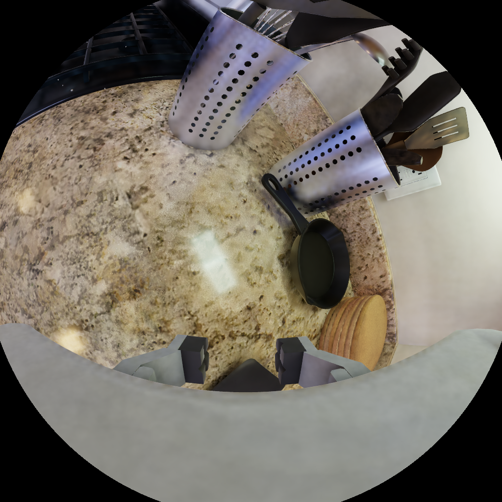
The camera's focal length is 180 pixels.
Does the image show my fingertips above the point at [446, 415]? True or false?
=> True.
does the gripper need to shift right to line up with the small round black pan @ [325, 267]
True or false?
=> True.
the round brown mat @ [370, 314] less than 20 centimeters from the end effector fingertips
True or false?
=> False.
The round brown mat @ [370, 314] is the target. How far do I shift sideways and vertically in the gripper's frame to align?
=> Right 23.1 centimeters / down 6.7 centimeters.
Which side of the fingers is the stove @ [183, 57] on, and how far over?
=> Left 11.6 centimeters.
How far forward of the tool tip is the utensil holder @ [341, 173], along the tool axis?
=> Approx. 10.0 centimeters.
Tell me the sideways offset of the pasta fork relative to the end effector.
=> Right 15.3 centimeters.
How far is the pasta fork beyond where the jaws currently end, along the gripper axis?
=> Approx. 1.9 centimeters.
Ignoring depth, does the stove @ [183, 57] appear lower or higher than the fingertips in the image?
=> Higher.
